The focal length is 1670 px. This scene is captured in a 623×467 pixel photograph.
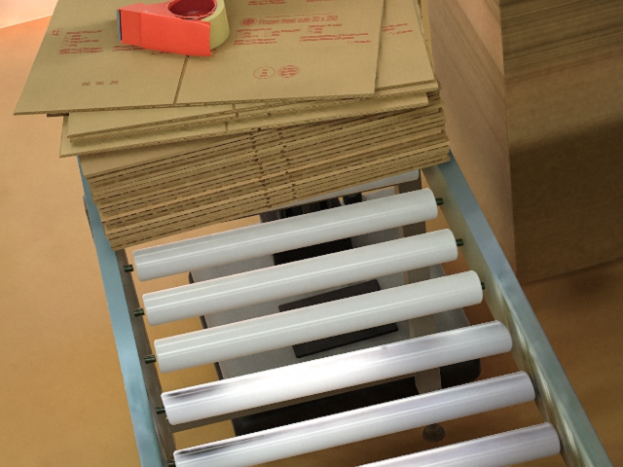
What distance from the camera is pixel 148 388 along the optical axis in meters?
2.27

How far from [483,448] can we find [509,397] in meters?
0.11

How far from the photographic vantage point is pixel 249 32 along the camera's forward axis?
253.8cm

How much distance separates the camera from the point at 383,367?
226.8 centimetres

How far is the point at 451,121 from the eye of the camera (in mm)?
3681

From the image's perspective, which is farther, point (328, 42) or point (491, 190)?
point (491, 190)

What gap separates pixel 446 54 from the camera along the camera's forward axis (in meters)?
3.55

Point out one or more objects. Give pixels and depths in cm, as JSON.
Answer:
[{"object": "red tape dispenser", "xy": [191, 32], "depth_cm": 247.5}, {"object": "flat brown cardboard box", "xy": [419, 89], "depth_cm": 238.3}, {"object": "silver roller conveyor", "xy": [211, 250], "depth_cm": 248.4}]

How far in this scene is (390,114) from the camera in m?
2.44

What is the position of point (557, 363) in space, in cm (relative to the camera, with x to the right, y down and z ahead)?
(31.9, 16.9, 216.8)

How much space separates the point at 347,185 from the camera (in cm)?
250.2

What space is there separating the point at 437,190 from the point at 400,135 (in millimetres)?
146

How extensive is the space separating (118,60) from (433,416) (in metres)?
0.75

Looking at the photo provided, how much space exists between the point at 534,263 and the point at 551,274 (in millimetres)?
56

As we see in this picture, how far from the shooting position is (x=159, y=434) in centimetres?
220.1

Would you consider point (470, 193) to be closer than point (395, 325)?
Yes

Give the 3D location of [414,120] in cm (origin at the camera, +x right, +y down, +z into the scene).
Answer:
(15.1, -16.7, 245.9)

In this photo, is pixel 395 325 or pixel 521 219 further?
pixel 521 219
